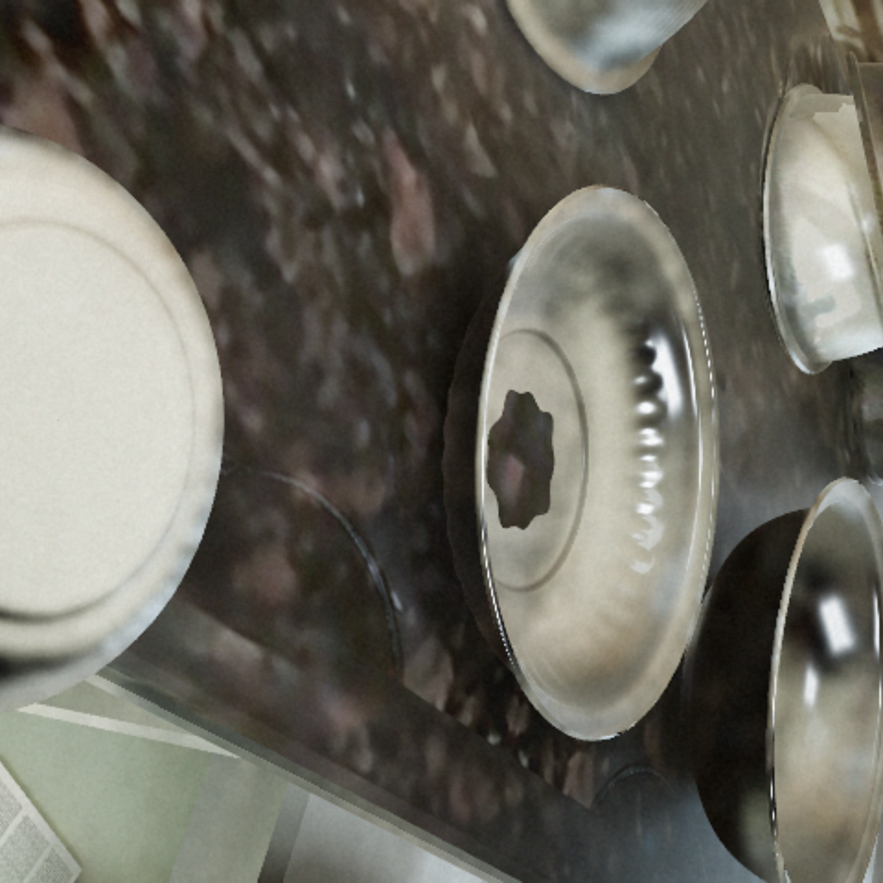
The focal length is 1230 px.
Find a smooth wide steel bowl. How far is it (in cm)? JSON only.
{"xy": [810, 791], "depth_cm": 58.4}
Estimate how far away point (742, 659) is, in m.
0.471
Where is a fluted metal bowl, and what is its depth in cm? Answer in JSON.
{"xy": [595, 595], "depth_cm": 43.3}
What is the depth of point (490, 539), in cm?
38.9
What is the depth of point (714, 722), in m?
0.477
